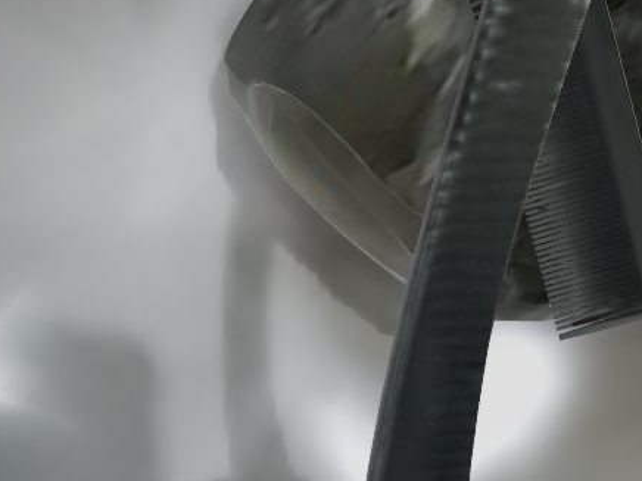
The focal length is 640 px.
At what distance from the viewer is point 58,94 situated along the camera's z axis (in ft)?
0.518

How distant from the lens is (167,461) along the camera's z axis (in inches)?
5.88

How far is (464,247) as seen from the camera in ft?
0.298

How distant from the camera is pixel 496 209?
0.091 m

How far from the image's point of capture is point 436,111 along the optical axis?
18.4 centimetres

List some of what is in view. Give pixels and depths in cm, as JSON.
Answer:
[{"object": "long black comb", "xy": [623, 278], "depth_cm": 16.0}]

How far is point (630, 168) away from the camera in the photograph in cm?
16.0
